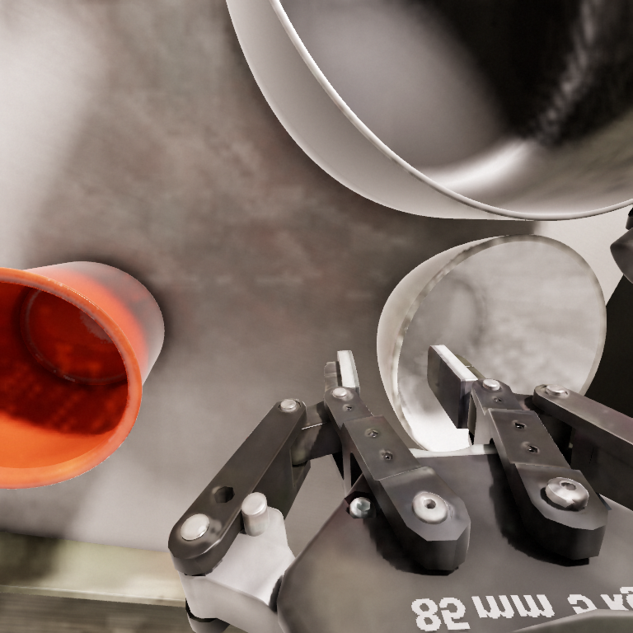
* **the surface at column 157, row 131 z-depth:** 18.5 cm
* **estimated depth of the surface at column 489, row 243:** 16.1 cm
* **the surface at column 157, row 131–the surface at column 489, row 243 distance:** 18.3 cm
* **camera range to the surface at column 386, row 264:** 23.4 cm
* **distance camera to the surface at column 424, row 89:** 20.6 cm
